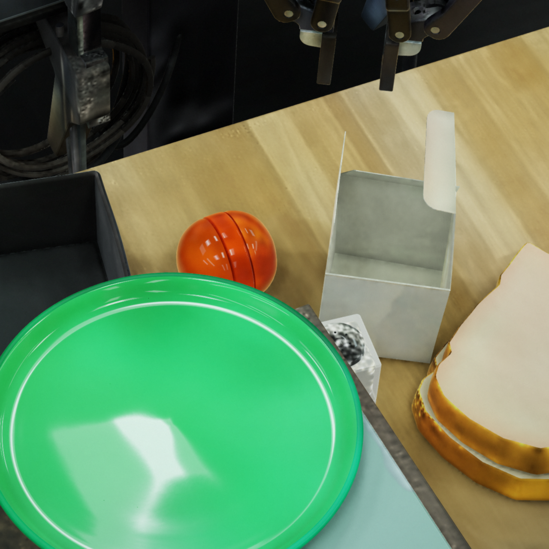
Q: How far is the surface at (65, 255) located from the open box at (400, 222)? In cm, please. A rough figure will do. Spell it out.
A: Twenty centimetres.
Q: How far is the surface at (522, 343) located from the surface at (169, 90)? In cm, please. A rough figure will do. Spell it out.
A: Fifty-one centimetres.
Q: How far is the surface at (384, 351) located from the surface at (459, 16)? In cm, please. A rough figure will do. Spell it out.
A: Twenty-four centimetres.
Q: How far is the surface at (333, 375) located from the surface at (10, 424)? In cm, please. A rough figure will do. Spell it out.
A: Sixteen centimetres.
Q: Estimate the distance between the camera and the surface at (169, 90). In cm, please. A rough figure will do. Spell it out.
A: One hundred sixty-four centimetres.
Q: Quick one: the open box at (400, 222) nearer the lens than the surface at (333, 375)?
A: Nope.
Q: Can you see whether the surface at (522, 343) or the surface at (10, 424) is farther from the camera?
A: The surface at (522, 343).
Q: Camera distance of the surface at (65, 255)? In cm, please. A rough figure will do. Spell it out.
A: One hundred twenty-eight centimetres.
